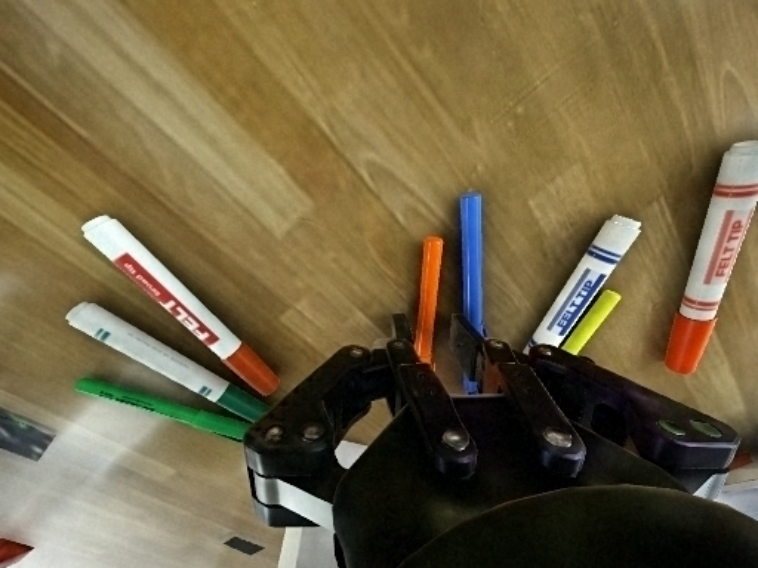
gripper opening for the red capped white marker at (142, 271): 1.4 cm
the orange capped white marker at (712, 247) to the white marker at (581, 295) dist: 6.7 cm
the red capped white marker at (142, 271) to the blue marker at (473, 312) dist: 17.4 cm
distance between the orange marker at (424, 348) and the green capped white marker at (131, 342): 17.1 cm
